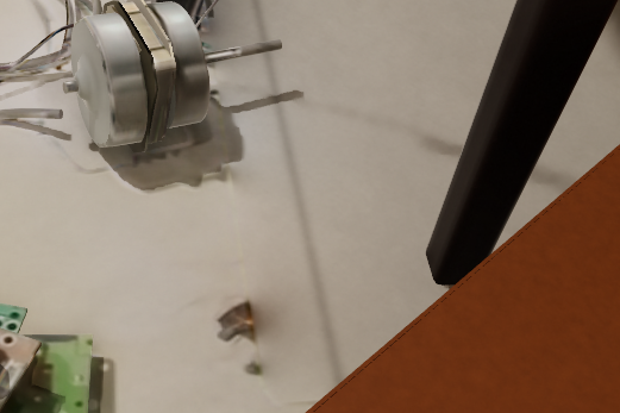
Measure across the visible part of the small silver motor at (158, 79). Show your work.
Actual size: about 9.9 cm
Opposite edges: (130, 147), (187, 13)
Size in the image = sqrt((187 - 130)^2 + (147 - 13)^2) = 146 px
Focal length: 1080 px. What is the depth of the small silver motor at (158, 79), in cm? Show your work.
Depth = focal length * actual size / size in the image = 1080 * 9.9 / 146 = 73.2 cm
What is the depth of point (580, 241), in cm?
42.4
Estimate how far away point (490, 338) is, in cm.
38.0
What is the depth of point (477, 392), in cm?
36.2
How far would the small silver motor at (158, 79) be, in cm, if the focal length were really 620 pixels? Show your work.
Depth = focal length * actual size / size in the image = 620 * 9.9 / 146 = 42.0 cm
